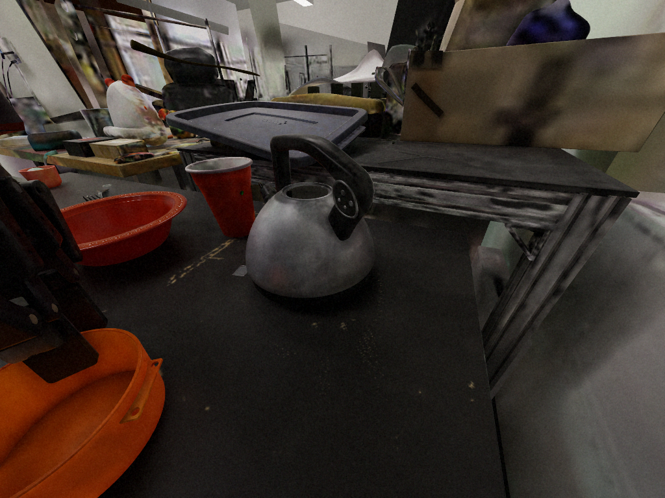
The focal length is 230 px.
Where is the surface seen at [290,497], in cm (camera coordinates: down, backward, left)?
(12.3, -11.3, 2.1)

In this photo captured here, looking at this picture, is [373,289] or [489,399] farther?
[373,289]

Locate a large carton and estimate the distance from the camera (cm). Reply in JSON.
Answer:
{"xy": [576, 103], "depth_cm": 40.9}

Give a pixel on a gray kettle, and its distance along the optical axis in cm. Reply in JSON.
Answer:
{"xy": [313, 249], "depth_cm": 18.9}

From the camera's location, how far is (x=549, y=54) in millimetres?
393

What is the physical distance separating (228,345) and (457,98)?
58.9cm

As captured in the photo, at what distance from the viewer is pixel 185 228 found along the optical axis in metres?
0.358

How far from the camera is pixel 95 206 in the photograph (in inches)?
12.90

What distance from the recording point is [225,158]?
0.326 m

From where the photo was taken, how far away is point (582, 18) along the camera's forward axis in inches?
14.74

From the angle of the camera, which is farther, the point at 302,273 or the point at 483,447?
the point at 302,273

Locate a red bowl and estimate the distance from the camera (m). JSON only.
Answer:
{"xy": [93, 222], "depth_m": 0.324}

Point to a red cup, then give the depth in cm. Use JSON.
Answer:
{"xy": [220, 183], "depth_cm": 27.5}

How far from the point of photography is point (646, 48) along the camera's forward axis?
35.1cm

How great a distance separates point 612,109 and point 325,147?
0.562 metres

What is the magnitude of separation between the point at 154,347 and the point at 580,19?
0.736 meters

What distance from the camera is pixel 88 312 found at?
159 millimetres

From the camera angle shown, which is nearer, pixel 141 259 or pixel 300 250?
pixel 300 250

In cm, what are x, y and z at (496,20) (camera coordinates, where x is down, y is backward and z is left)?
(-42.2, -42.5, -30.2)

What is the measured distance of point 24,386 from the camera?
135 mm
